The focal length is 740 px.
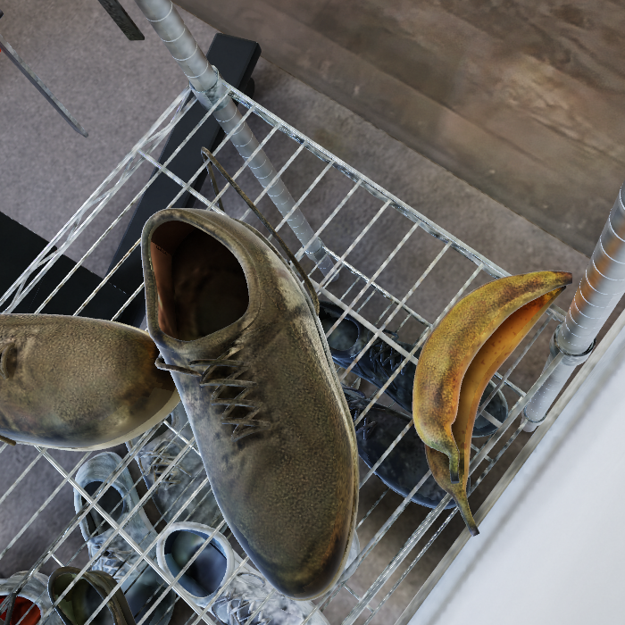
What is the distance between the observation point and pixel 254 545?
1.575ft

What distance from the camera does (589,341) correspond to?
0.486m

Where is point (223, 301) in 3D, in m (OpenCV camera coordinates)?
(-0.066, -0.008, 0.551)

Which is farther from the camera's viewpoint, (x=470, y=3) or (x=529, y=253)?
(x=470, y=3)

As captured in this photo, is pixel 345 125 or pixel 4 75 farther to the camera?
pixel 4 75

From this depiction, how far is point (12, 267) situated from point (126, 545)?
45.2 centimetres

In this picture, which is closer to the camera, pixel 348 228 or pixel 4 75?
pixel 348 228

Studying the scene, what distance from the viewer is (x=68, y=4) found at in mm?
1444

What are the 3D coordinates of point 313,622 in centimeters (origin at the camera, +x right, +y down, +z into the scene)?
(0.2, 37.0, 88.2)

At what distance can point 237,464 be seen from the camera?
1.578 ft

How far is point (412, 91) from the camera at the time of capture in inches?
49.24

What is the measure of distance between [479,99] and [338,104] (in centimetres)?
23.8

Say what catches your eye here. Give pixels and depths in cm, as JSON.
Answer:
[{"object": "brown shoe", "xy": [235, 377], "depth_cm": 47.4}, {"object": "yellow brown banana", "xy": [443, 368], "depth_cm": 48.4}]

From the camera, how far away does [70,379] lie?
528 millimetres

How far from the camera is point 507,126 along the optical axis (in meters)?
1.199

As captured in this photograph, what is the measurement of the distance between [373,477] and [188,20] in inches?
35.37

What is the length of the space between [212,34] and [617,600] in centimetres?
137.8

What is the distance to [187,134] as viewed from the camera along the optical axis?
1.175 meters
